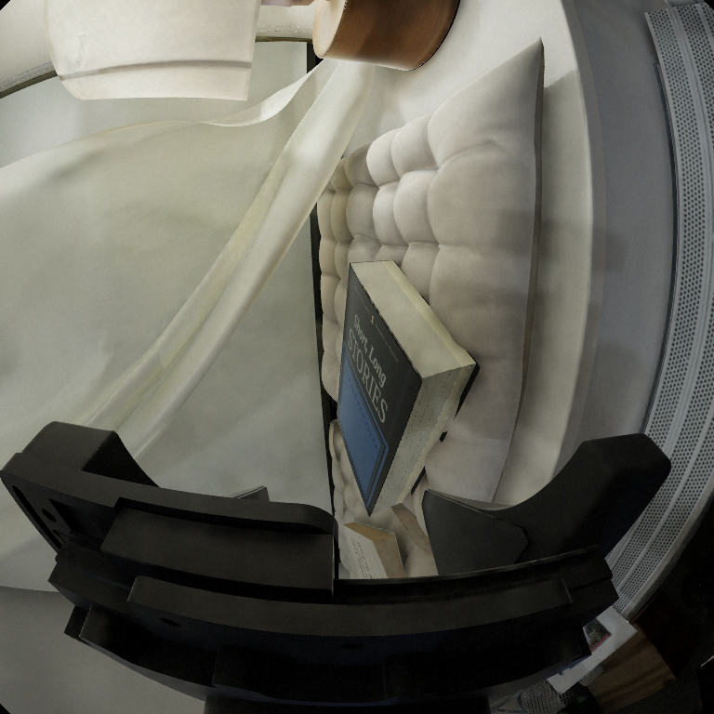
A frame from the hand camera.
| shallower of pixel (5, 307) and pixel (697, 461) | Pixel (697, 461) |
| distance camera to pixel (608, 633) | 296 millimeters |
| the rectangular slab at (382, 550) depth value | 358 millimeters |
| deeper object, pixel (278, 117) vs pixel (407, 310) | Pixel (278, 117) |
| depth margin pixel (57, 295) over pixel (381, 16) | 147 millimeters |
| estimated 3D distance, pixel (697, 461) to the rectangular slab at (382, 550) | 379 millimeters |
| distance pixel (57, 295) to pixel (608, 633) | 949 millimeters |
